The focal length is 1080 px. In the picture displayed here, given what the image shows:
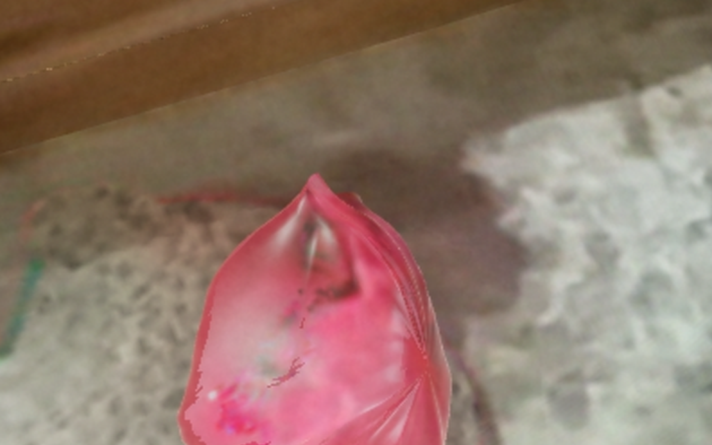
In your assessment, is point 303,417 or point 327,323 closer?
point 303,417

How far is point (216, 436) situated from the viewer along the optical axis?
0.490 m

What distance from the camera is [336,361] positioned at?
0.504 metres

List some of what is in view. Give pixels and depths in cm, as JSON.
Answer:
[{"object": "pink plastic bag", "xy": [282, 406], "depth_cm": 48.7}]

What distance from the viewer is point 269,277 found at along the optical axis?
0.534 metres

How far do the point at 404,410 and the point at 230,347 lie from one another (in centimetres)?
8.9

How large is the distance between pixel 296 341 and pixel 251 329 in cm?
2.4

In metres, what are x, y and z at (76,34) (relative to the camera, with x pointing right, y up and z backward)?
(-0.140, 0.094, -0.554)

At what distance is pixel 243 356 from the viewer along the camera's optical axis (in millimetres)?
516

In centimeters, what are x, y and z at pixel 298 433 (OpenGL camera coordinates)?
(-2.5, -9.3, -47.6)

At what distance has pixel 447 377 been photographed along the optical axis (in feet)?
1.867

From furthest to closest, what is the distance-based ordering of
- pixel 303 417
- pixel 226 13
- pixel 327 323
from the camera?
pixel 226 13 > pixel 327 323 > pixel 303 417

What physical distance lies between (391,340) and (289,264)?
0.206 ft

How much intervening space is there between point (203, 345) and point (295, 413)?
0.075 m

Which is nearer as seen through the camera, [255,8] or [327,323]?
[327,323]

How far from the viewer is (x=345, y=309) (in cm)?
51.7

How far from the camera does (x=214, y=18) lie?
0.586 meters

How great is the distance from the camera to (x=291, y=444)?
472 mm
